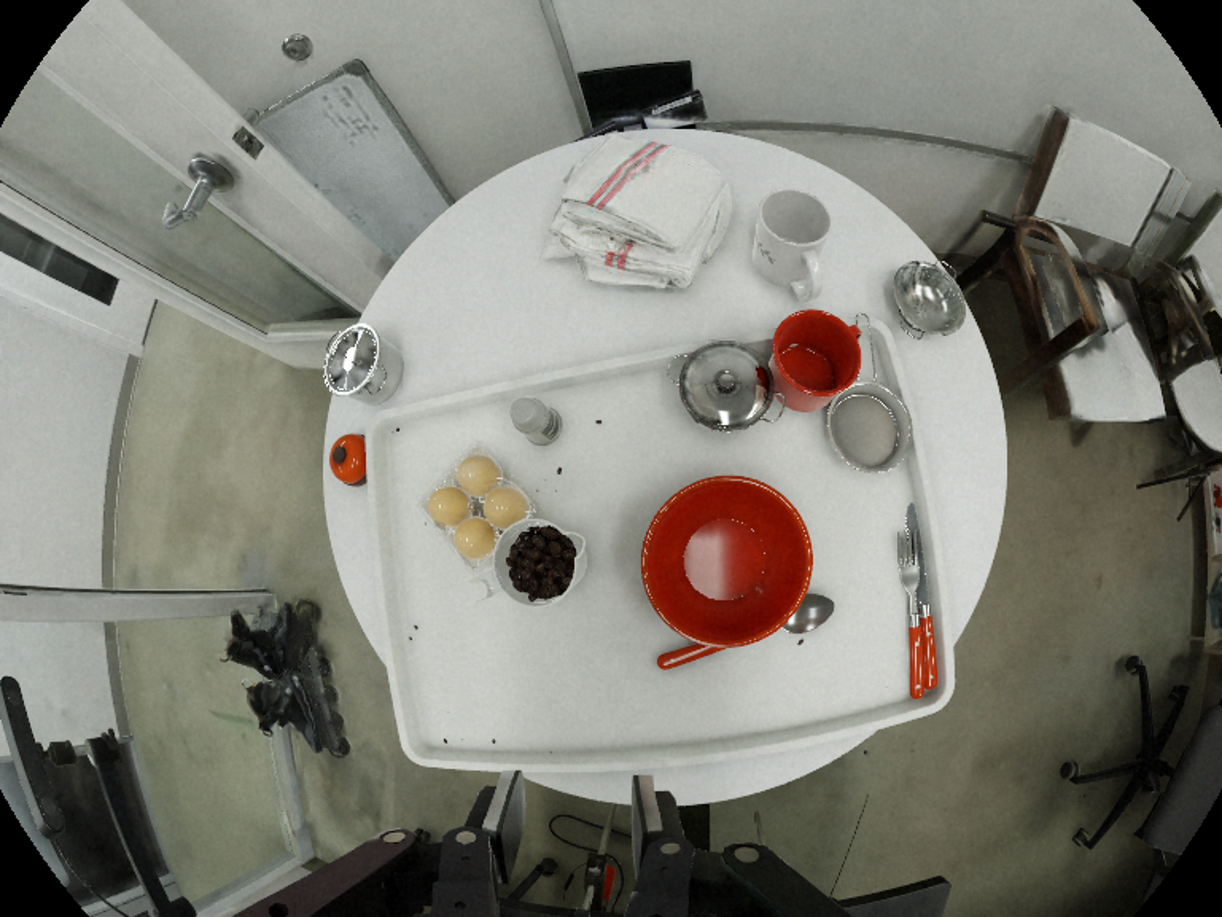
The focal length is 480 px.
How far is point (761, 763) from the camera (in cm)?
43.7
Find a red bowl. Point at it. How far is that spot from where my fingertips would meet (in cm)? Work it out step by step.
Where the fingertips would meet: at (577, 793), depth ~ 13.5 cm
Red bowl: at (692, 573), depth ~ 48.1 cm
Ahead = object depth - fingertip depth = 48.1 - 13.5 = 34.6 cm
Right of the fingertips ~ 9.6 cm
Down from the fingertips ~ 0.6 cm
Total distance = sqrt(ahead**2 + right**2 + down**2) = sqrt(34.6**2 + 9.6**2 + 0.6**2) = 35.9 cm
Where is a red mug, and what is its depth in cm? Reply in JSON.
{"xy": [815, 358], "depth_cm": 49.8}
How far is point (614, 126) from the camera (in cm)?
76.9
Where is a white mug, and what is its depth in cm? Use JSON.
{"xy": [791, 257], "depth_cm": 45.5}
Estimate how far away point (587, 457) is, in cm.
52.6
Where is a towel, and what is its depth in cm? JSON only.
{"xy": [673, 180], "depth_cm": 49.3}
